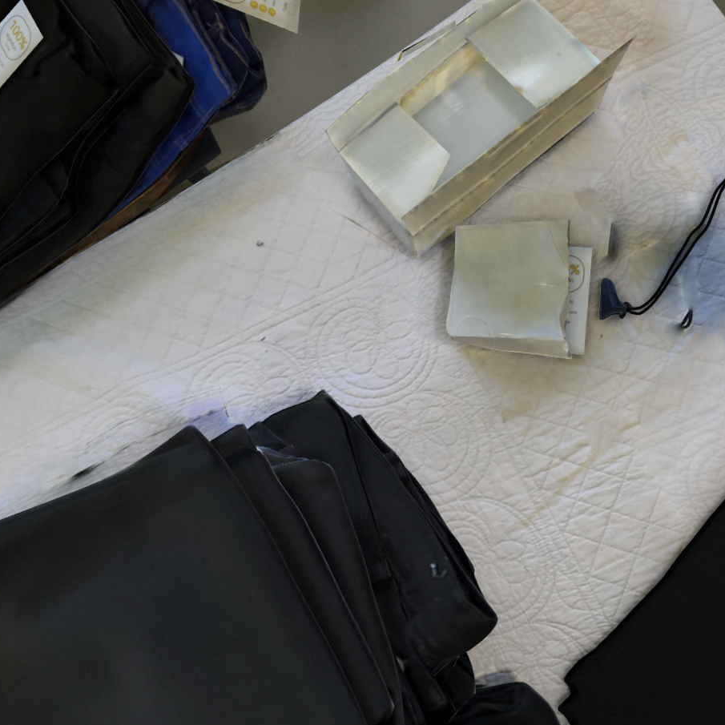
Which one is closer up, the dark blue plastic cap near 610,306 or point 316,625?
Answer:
Point 316,625.
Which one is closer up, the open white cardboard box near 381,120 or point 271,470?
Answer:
Point 271,470.
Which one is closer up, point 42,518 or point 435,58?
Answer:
Point 42,518.
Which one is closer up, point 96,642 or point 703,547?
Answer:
Point 96,642.
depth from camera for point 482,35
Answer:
60.3 centimetres.
